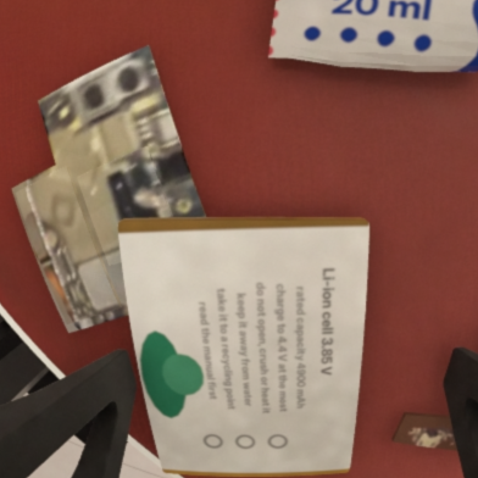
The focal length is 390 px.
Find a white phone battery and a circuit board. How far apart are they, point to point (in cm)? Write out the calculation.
White phone battery: at (250, 310), depth ~ 9.8 cm
Circuit board: at (103, 153), depth ~ 9.4 cm
Difference across the image ~ 5.7 cm
Depth difference = 9.8 - 9.4 = 0.4 cm
Total distance = sqrt(difference across the image**2 + depth difference**2) = sqrt(5.7**2 + 0.4**2) = 5.7 cm
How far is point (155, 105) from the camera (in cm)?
9.1
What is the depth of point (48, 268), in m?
0.099
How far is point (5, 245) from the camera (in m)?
0.102
